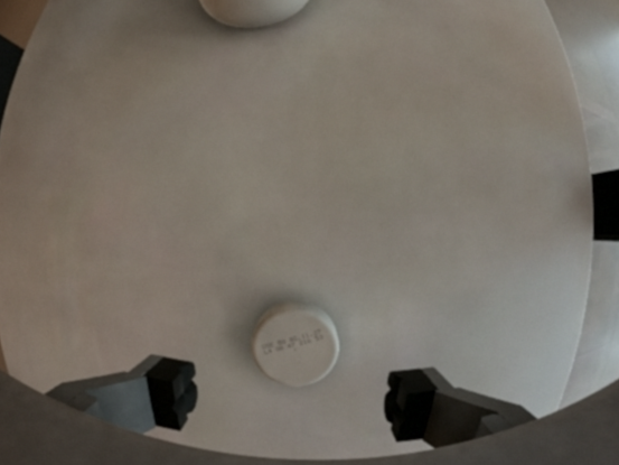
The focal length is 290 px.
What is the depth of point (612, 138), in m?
0.818
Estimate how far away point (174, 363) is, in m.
0.074
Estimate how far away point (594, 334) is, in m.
0.839
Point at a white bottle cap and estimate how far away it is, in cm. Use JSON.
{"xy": [308, 353], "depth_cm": 11.6}
